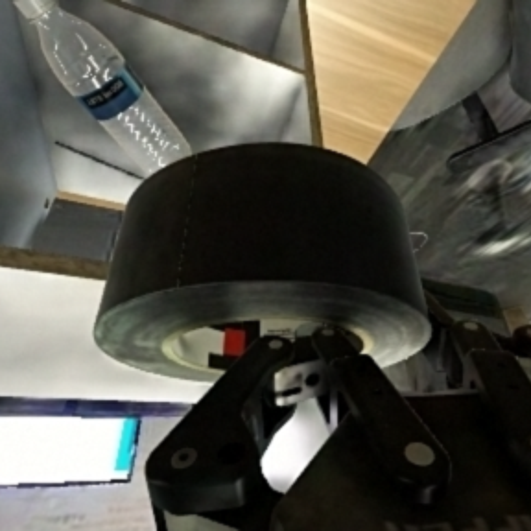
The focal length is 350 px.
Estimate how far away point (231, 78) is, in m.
0.41
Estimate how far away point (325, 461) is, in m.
0.08
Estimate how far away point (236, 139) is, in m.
0.48
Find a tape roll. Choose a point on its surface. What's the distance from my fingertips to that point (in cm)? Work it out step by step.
Where the fingertips would meet: at (372, 307), depth ≈ 17.0 cm
Tape roll: at (220, 286), depth ≈ 9.0 cm
Forward = object depth - fingertip depth = 9.0 - 17.0 = -8.0 cm
Right of the fingertips ≈ -5.4 cm
Down from the fingertips ≈ -1.4 cm
Total distance = sqrt(forward^2 + right^2 + down^2) = sqrt((-8.0)^2 + (-5.4)^2 + (-1.4)^2) = 9.8 cm
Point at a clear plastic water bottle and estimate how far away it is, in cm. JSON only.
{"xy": [152, 133], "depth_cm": 39.9}
